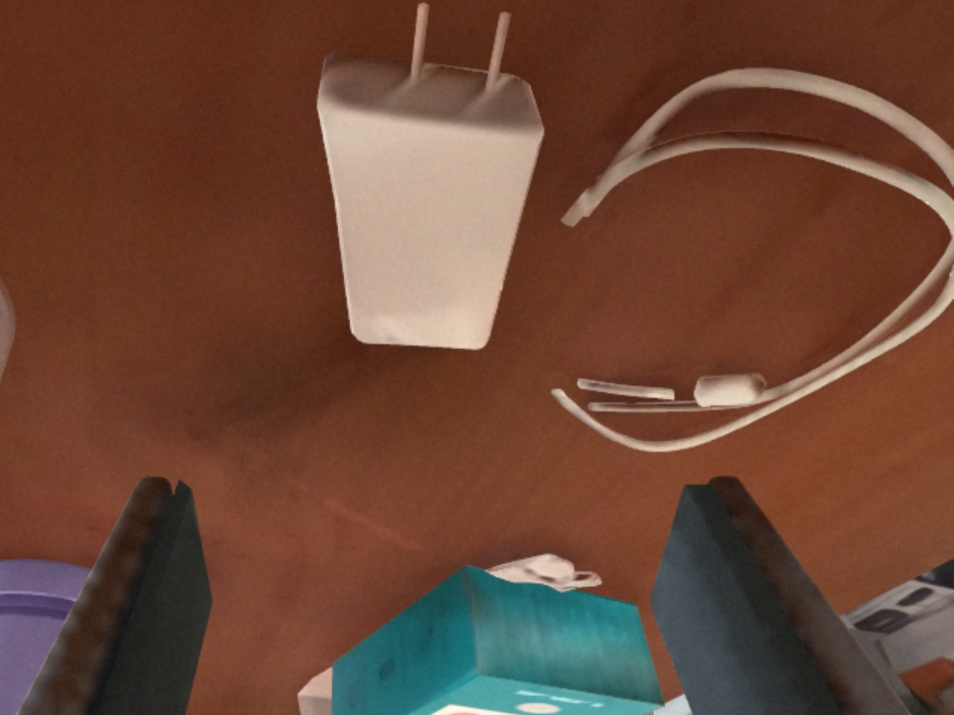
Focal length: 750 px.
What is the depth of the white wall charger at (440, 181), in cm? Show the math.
Real size ~ 6.3 cm
Opposite edges: (416, 22), (465, 348)
Apparent size = sqrt((465 - 416)**2 + (348 - 22)**2) = 330 px
Distance from the camera = focal length * real size / apparent size = 750 * 6.3 / 330 = 14.3 cm
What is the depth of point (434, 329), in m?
0.159
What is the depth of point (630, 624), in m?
0.330
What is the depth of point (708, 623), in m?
0.085
